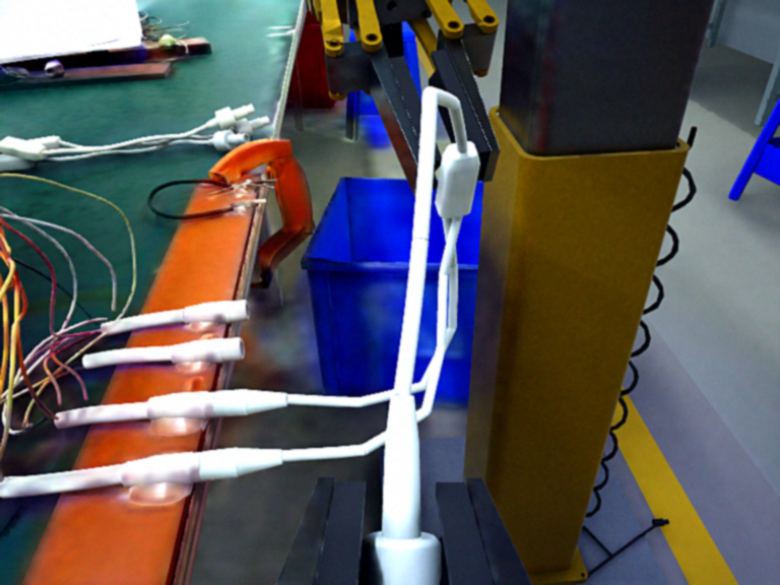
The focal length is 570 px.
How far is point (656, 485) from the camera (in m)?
1.108
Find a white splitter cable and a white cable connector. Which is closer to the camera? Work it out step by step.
White splitter cable: pixel (223, 139), depth ~ 55.4 cm
White cable connector: pixel (222, 459), depth ~ 24.0 cm
Compare the depths: 24.0 < 55.4
Closer to the camera: white cable connector
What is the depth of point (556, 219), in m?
0.552
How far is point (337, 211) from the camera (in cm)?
135.7
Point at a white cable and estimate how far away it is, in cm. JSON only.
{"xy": [18, 150], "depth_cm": 53.0}
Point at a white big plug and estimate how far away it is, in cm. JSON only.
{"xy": [405, 561], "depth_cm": 12.7}
